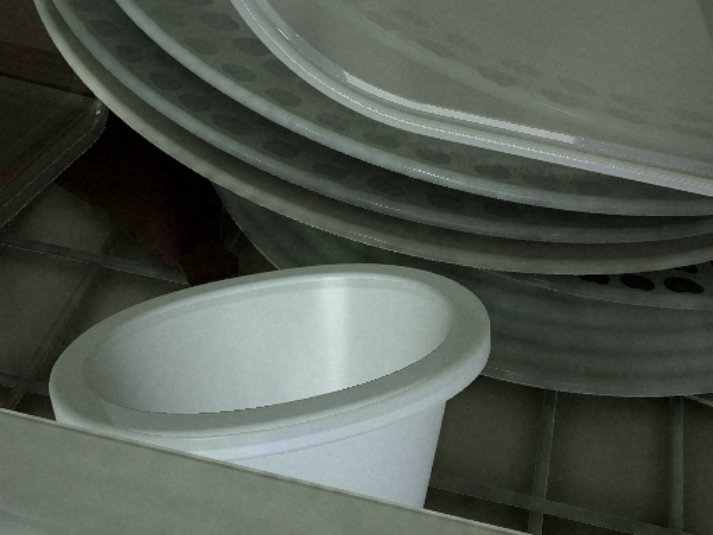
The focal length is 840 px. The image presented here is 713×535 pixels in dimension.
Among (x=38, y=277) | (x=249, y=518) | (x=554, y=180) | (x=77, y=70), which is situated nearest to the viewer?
(x=249, y=518)

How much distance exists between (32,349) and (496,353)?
0.429 ft

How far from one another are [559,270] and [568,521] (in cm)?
7.1

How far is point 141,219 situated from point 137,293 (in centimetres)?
2.3

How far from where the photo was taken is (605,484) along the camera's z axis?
0.22 meters

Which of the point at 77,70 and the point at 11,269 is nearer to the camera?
the point at 77,70

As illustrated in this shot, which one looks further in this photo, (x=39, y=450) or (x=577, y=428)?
(x=577, y=428)

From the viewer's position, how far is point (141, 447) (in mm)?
74

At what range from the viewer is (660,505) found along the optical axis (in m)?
0.21

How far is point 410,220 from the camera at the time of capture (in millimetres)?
186

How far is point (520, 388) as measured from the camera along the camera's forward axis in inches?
9.32

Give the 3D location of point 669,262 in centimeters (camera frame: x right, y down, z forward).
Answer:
(6.9, -0.1, 18.6)

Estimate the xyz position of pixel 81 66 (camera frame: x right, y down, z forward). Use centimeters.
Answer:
(-6.6, -4.8, 20.1)

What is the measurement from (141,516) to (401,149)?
0.12 meters

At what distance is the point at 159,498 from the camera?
7.1 cm

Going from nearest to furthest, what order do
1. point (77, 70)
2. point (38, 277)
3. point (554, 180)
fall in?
point (554, 180)
point (77, 70)
point (38, 277)

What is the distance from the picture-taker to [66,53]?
0.20 m

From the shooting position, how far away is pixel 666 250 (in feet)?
0.62

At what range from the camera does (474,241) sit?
0.18 metres

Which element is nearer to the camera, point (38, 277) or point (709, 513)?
point (709, 513)

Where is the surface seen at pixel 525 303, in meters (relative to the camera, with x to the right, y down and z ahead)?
(0.046, 0.010, 0.226)

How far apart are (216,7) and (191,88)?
0.03 m

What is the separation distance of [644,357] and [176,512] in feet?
0.58
